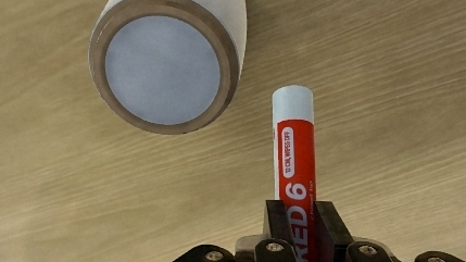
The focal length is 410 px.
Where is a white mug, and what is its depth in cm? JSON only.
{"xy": [185, 67], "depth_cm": 21.0}
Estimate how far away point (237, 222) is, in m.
0.44
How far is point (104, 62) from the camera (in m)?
0.21
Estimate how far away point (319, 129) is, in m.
0.37
